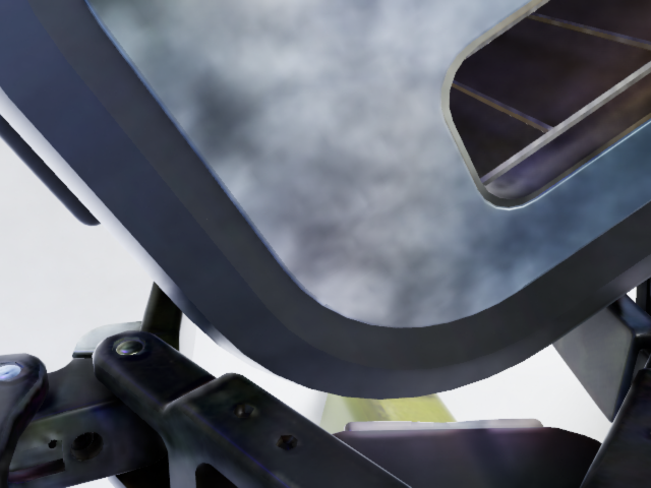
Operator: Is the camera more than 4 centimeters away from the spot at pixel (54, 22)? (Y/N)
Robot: Y.
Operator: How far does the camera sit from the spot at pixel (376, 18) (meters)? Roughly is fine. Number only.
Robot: 0.09
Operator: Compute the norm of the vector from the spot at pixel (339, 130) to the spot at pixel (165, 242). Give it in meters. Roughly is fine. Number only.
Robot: 0.03
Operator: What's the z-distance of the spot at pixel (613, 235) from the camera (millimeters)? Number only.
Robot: 121
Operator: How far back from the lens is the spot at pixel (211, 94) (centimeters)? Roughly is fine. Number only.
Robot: 8
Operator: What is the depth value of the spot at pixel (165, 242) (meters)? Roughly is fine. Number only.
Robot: 0.10
